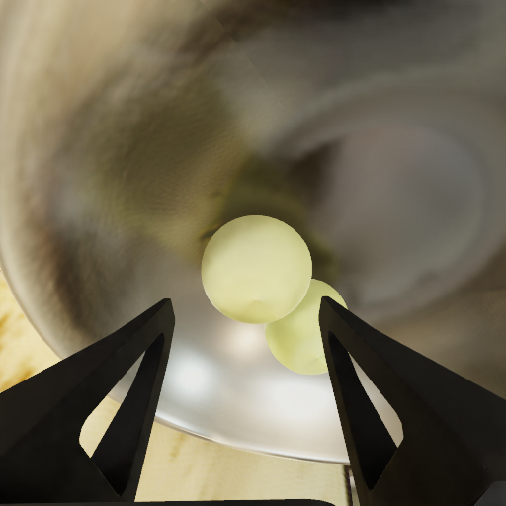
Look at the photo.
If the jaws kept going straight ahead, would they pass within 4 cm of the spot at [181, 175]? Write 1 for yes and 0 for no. 0
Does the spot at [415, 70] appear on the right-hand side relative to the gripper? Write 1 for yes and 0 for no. 1
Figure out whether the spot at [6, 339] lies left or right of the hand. My answer: left.
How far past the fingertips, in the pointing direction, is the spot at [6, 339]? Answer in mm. That'd be 15 mm.
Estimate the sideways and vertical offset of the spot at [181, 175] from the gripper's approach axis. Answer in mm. You'd move 27 mm to the left and 54 mm up.
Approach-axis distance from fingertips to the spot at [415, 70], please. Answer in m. The spot at [415, 70]: 0.025 m.
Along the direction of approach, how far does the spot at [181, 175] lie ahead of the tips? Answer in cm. Looks like 2.1 cm.
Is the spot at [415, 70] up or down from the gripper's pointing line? Go up.
